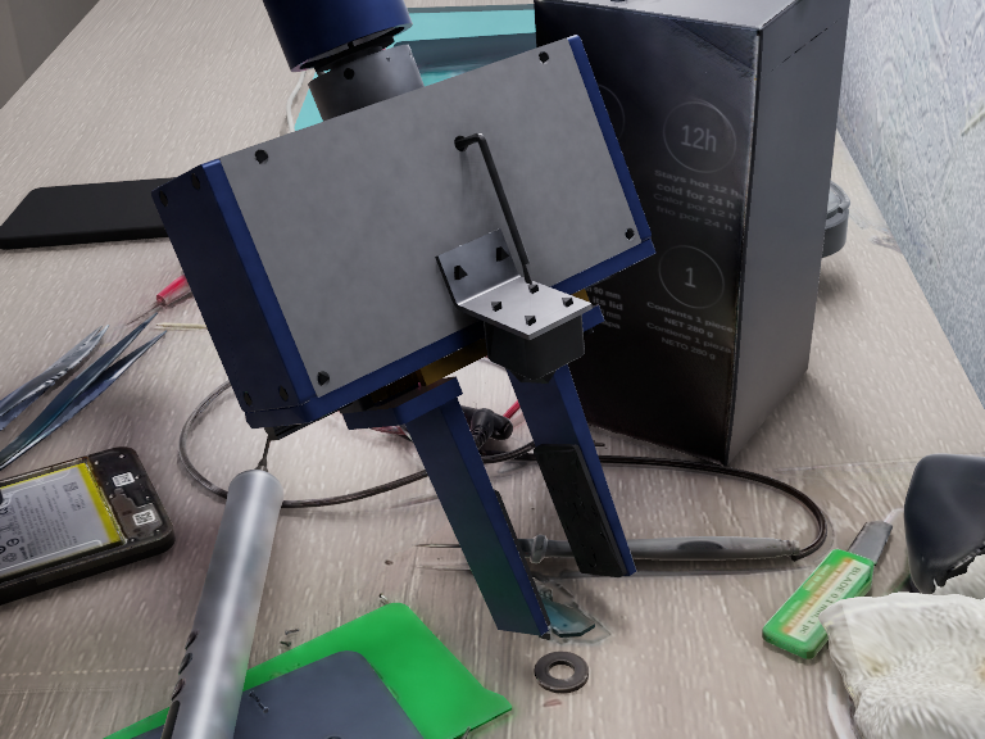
The width of the dark grey washer @ (571, 660) is 19mm.
Between the silver electric screwdriver @ (219, 678) and the black probe cable @ (811, 547), the one lying at greater depth is the black probe cable.
Given the dark grey washer @ (571, 660) and the open black phone @ (104, 509), the farther one from the lens is the open black phone.
The distance from the camera to the small green case @ (822, 592) is 491mm.
